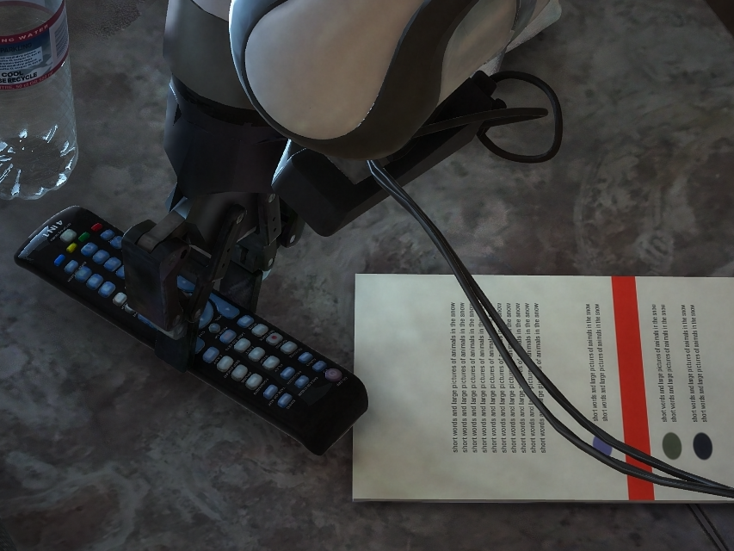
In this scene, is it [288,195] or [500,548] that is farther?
[500,548]

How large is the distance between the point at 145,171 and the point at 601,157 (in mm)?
259

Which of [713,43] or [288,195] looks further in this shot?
[713,43]

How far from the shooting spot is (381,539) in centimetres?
154.5

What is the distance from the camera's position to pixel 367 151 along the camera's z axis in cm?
131.5

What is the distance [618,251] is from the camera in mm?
1677

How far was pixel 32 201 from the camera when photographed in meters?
1.693

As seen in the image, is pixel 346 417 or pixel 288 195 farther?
pixel 346 417

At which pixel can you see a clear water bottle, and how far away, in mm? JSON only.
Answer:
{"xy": [1, 105], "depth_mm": 1626}

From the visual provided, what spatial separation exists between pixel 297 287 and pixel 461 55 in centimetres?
35.8

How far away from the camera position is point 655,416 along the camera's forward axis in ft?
5.233

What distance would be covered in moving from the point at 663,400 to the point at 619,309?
0.216 feet

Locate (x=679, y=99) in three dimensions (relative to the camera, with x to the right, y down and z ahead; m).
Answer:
(0.181, -0.102, 1.756)

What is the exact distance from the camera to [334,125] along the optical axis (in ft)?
4.264

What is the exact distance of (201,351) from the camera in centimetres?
156.7

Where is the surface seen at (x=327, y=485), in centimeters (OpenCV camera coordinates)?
(-2.0, 10.9, 156.6)

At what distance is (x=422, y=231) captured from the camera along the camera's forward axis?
168.4 cm

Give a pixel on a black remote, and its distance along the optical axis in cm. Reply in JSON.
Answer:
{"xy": [256, 346], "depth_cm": 156.8}

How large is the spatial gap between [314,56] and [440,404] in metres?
0.356
